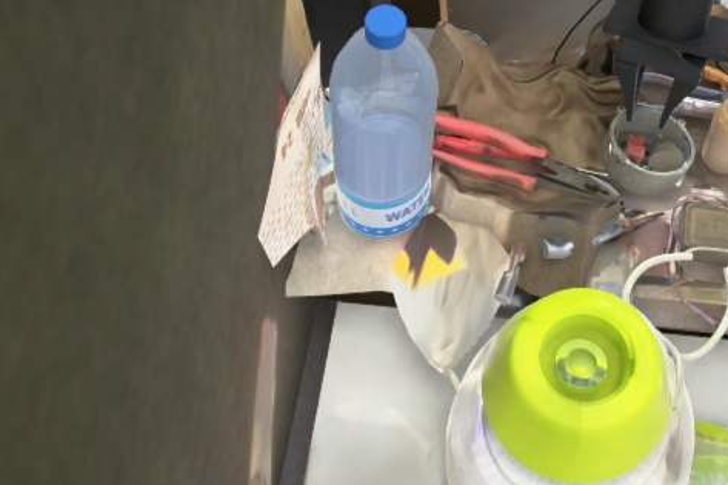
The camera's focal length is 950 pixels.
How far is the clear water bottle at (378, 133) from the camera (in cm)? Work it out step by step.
True size ≈ 8.2 cm
Edge pixels: (331, 133), (433, 133)
Size in the image = 433 - 331 = 102 px
Depth = focal length · true size / size in the image = 950 · 8.2 / 102 = 76.4 cm
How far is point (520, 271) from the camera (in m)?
0.864
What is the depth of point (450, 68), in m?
0.952
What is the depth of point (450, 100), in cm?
96.1
